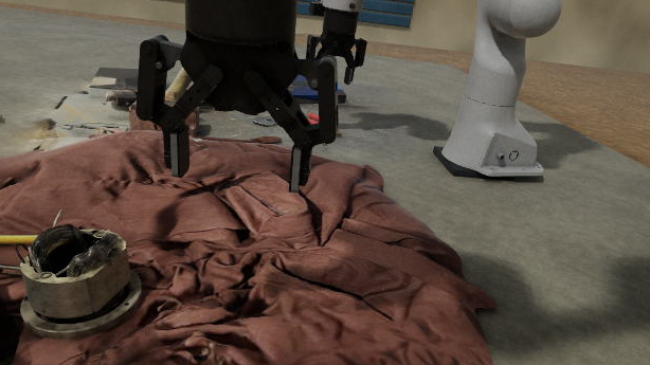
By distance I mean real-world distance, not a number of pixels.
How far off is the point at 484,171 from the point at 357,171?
309mm

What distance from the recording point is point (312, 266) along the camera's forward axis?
596 mm

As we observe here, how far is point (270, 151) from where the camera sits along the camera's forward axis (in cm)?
92.0

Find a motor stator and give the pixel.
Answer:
(53, 280)

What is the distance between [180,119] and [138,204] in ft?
1.137

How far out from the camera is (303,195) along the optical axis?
2.516ft

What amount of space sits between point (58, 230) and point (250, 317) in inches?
8.26

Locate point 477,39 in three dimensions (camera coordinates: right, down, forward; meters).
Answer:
(0.319, -0.298, 1.064)

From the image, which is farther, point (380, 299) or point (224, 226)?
point (224, 226)

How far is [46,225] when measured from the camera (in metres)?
0.634

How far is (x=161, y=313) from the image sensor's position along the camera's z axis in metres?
0.516

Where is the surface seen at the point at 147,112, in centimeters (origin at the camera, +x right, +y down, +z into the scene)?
(-13.0, -5.1, 37.6)

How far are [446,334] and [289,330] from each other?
167mm

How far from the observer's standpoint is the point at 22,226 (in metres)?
0.630

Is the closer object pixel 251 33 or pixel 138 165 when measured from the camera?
pixel 251 33

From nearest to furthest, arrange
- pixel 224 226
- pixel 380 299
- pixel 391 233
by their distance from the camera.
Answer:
pixel 380 299, pixel 224 226, pixel 391 233

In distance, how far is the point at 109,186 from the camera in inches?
28.53

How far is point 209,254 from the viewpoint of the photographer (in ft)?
1.999
